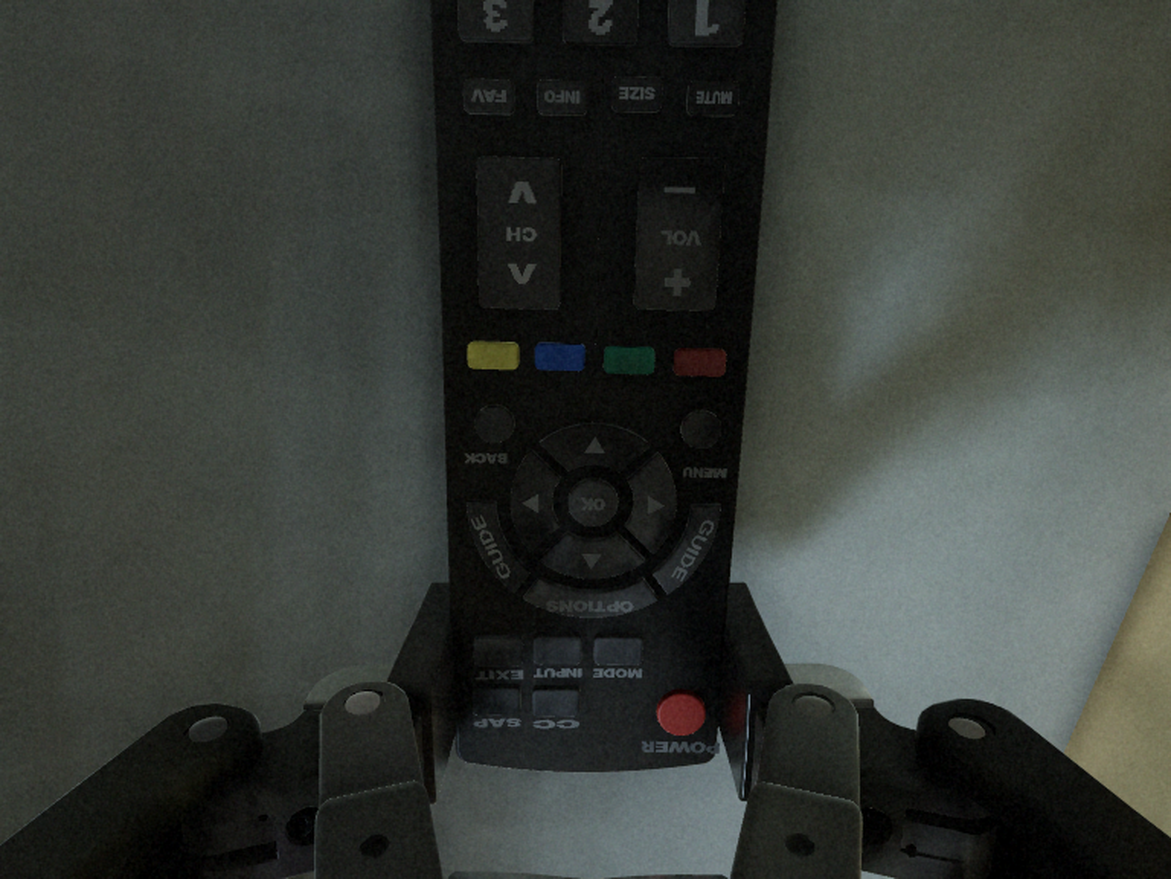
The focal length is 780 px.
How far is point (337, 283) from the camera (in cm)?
15.0
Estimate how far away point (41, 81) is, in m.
0.138
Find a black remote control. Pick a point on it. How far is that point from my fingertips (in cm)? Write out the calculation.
Where the fingertips would meet: pixel (587, 615), depth ≈ 15.4 cm
Black remote control: pixel (587, 643), depth ≈ 13.2 cm
Forward = object depth - fingertip depth = 13.2 - 15.4 = -2.2 cm
Right of the fingertips ≈ 0.0 cm
Down from the fingertips ≈ 0.0 cm
Distance = √(forward² + right² + down²) = √((-2.2)² + 0.0² + 0.0²) = 2.2 cm
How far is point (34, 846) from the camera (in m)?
0.081
